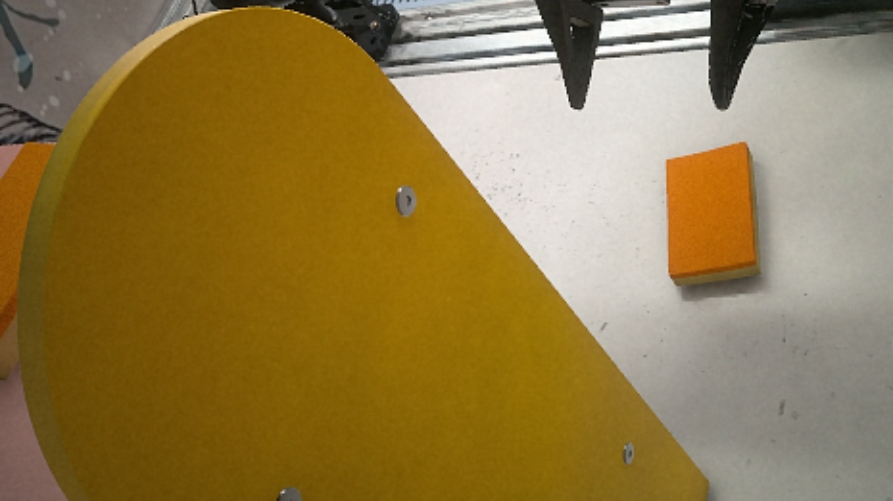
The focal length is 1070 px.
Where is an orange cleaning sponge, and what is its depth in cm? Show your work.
Position in the image: (701, 179)
Endpoints: (666, 216), (756, 211)
Size in pixels = √((756 − 666)² + (216 − 211)²) = 90 px
True size ≈ 7.1 cm
Depth = focal length × true size / size in pixels = 1070 × 7.1 / 90 = 84.4 cm
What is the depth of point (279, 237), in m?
0.373
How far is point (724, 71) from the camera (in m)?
0.650
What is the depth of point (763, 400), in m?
0.754
